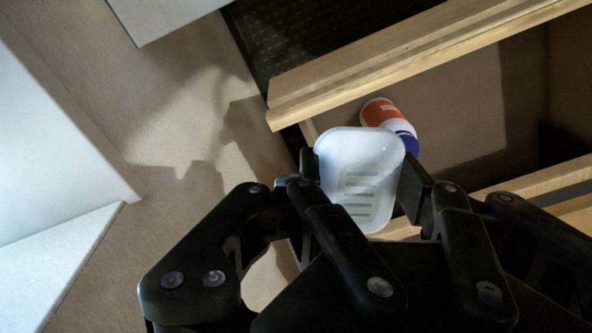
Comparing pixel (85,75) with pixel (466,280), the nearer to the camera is pixel (466,280).
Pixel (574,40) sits 370 millimetres from the camera.
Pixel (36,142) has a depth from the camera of 223 millimetres.
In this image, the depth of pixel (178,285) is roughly 75 millimetres.
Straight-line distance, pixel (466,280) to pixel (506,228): 55 millimetres.
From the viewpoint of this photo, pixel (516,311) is 69 millimetres away.
